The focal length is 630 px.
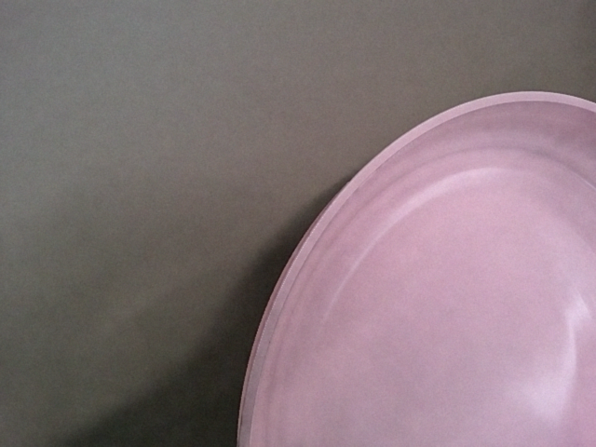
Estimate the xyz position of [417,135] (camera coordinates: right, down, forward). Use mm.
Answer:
(32, -24, 170)

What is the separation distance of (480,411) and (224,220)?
10.9 centimetres

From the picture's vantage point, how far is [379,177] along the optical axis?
0.18 meters

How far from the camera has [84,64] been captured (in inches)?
8.12

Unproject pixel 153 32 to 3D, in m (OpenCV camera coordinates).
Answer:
(-0.049, -0.065, 0.213)

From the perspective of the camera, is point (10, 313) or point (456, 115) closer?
point (456, 115)

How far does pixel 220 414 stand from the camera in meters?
0.23

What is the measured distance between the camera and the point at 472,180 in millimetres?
206

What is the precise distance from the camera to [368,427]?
19.3 cm

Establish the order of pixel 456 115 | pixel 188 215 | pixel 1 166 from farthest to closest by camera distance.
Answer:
pixel 188 215
pixel 1 166
pixel 456 115

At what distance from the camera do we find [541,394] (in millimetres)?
223

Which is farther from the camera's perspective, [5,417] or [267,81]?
[267,81]

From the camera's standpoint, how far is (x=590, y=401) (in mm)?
235

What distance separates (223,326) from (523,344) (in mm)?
105

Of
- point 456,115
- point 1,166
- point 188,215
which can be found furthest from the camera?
point 188,215

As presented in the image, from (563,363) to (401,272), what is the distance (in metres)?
0.08

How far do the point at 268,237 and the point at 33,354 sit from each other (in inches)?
3.44

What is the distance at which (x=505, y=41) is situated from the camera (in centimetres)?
25.9

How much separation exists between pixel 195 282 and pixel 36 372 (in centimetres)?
5.9

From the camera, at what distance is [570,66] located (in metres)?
0.27

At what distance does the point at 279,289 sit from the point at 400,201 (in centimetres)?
5.8

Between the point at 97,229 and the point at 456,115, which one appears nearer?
the point at 456,115

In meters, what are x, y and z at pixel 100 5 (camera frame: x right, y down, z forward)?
(-0.065, -0.072, 0.207)
